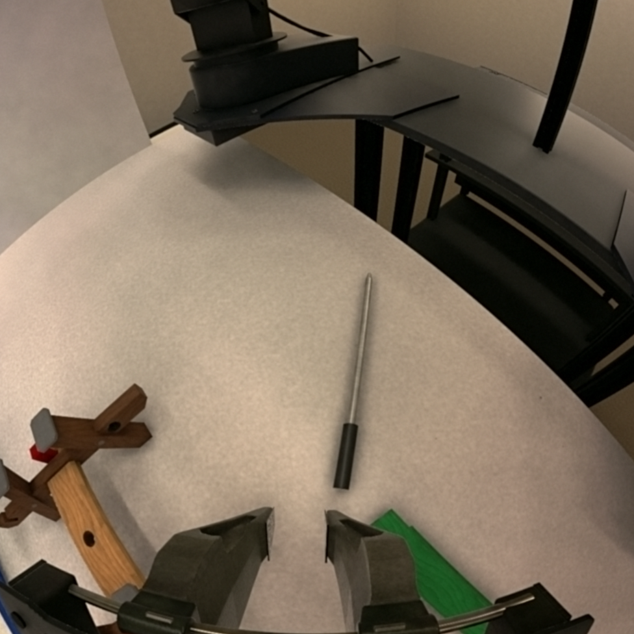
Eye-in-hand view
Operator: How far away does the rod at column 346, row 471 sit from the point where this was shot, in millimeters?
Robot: About 196 mm.
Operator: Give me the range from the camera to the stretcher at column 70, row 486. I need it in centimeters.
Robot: About 15.7 cm.
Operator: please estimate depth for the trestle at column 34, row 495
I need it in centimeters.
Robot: About 15.0 cm.
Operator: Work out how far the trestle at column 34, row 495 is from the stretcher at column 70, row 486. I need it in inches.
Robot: About 1.8 in.
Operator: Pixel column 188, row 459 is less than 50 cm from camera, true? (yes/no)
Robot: Yes.
